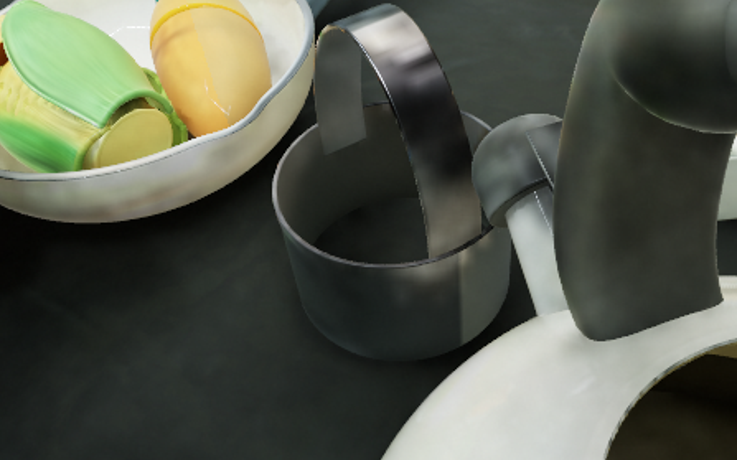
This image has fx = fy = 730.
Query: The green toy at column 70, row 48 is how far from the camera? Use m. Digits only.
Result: 0.195
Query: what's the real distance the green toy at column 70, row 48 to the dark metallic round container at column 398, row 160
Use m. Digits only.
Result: 0.093
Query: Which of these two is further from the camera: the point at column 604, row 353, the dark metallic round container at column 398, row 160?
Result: dark metallic round container at column 398, row 160
